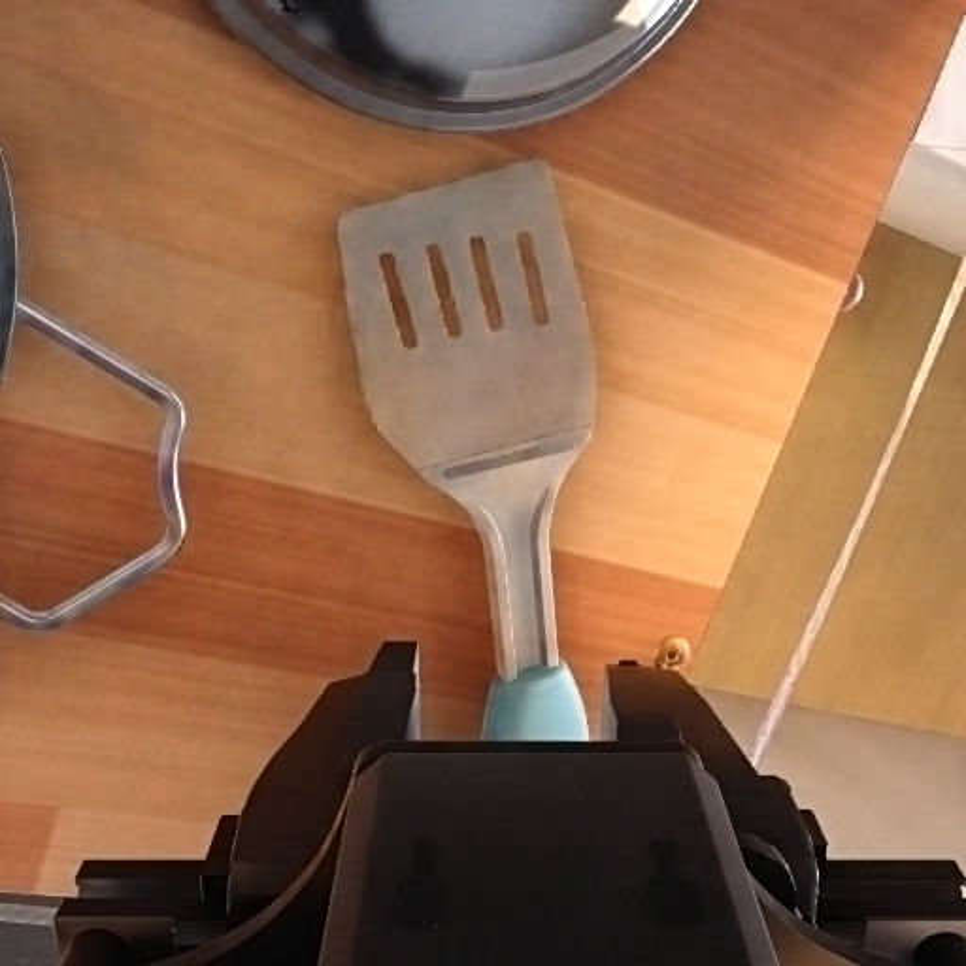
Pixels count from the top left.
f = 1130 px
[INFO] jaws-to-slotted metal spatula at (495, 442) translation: Left by 0 centimeters, then up by 4 centimeters, then forward by 1 centimeter
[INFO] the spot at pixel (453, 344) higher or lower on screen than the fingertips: Higher
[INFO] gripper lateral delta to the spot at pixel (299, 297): Left by 3 centimeters
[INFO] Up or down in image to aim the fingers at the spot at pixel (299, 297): Up
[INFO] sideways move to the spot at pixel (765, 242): Right by 4 centimeters
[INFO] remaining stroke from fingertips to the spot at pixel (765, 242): 5 centimeters
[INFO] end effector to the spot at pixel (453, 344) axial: 2 centimeters
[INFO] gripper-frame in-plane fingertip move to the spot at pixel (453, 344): Left by 1 centimeter, then up by 5 centimeters
